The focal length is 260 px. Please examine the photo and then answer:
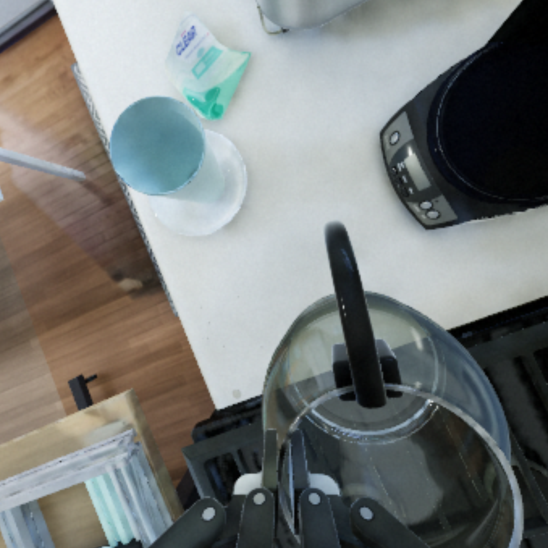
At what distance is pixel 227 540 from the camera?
0.322ft

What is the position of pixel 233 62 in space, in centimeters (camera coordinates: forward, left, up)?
(31.1, 5.2, 28.3)

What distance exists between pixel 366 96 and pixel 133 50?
343 mm

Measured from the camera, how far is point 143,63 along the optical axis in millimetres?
350

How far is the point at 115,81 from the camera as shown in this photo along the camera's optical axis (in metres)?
0.360

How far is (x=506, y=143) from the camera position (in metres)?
0.245

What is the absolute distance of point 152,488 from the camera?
467 millimetres

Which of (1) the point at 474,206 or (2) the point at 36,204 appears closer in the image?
(1) the point at 474,206

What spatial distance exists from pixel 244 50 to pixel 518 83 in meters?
0.319

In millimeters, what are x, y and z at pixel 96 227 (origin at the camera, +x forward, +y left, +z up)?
(1420, 988, 292)

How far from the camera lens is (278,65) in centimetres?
31.8

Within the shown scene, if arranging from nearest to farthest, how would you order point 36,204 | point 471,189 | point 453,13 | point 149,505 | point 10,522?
point 471,189
point 453,13
point 149,505
point 10,522
point 36,204

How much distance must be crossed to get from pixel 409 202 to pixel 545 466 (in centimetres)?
38.0

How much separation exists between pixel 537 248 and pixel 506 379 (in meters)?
0.172

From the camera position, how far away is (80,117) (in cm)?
137.2

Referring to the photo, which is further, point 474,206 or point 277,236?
point 277,236

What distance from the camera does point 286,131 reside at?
1.066 ft
